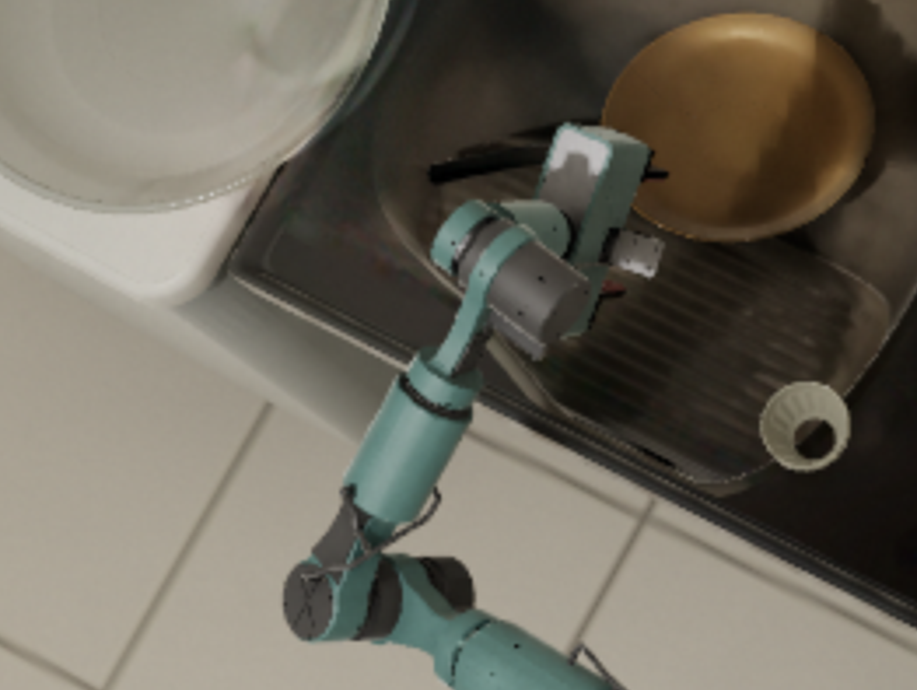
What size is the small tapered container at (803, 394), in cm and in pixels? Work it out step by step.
Physical span ≈ 7.0 cm
Edge pixels: (760, 425), (850, 425)
Span in the image = 850 − 760 = 90 px
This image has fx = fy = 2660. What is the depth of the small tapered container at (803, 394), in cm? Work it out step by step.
Depth = focal length × physical span / span in the image = 2660 × 7.0 / 90 = 206.9 cm
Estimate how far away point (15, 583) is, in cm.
312.7
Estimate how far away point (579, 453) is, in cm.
210.2
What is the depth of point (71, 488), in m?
3.14
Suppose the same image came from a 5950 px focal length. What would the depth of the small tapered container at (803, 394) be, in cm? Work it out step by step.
Depth = focal length × physical span / span in the image = 5950 × 7.0 / 90 = 462.8 cm
